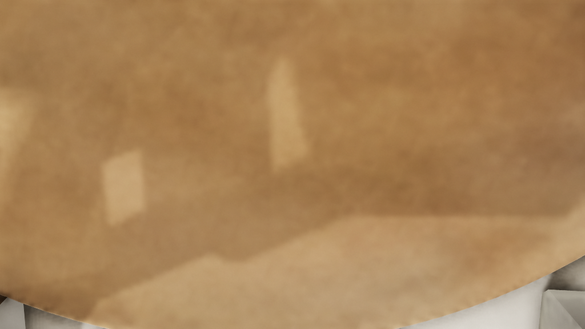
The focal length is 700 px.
- point (x=239, y=135) range from camera: 10 cm
- point (x=256, y=219) range from camera: 11 cm
- point (x=53, y=328) range from camera: 12 cm
- point (x=271, y=124) range from camera: 10 cm
- point (x=499, y=324) range from camera: 12 cm
